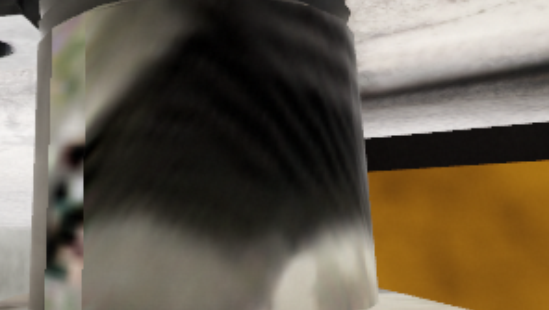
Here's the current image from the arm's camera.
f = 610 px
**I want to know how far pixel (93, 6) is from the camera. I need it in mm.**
73

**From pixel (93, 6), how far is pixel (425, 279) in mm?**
1821

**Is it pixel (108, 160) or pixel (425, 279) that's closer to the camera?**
pixel (108, 160)

